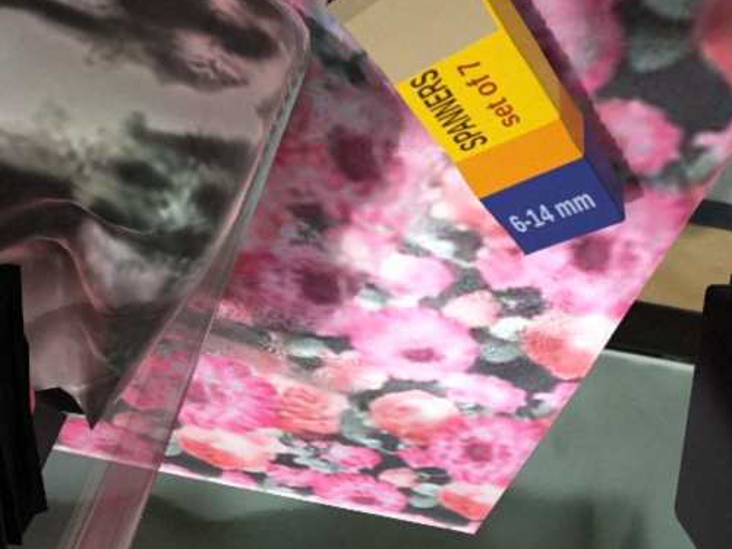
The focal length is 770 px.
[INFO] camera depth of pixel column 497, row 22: 20.0 centimetres
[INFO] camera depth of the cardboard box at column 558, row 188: 23.6 centimetres
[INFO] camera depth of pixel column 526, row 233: 25.3 centimetres
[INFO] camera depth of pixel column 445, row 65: 21.1 centimetres
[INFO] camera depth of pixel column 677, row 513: 8.3 centimetres
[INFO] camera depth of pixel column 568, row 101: 23.0 centimetres
